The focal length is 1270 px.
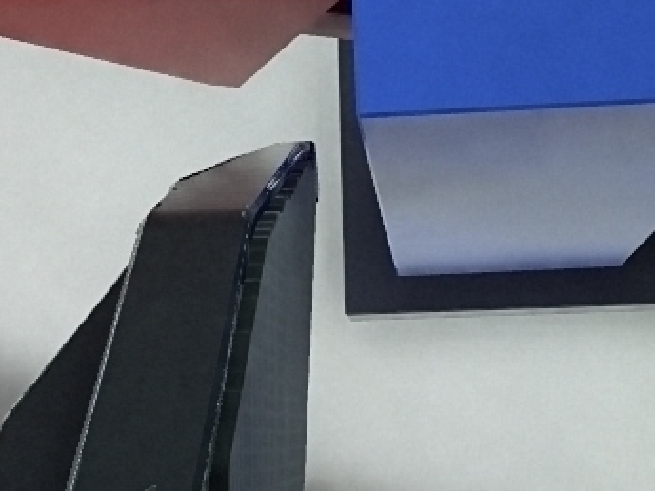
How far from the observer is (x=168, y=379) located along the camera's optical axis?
7.1cm

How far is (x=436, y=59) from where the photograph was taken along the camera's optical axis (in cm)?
9.0

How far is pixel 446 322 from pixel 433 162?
7.5 cm

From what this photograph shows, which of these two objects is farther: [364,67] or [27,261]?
[27,261]

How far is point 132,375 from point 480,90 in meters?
0.033

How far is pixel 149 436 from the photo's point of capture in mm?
67

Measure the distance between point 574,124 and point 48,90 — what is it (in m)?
0.112

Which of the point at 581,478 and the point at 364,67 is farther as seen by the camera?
the point at 581,478

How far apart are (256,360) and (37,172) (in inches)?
4.60

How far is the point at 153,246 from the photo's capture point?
0.267 feet

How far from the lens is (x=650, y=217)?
0.436 feet

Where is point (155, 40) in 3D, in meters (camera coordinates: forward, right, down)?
(0.103, -0.014, -0.016)

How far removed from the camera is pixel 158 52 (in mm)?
106

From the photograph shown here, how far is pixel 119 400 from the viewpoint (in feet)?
0.229

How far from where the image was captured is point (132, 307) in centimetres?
7.6

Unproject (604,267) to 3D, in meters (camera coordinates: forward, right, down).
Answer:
(0.168, 0.037, 0.003)

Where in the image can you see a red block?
(214, 8)
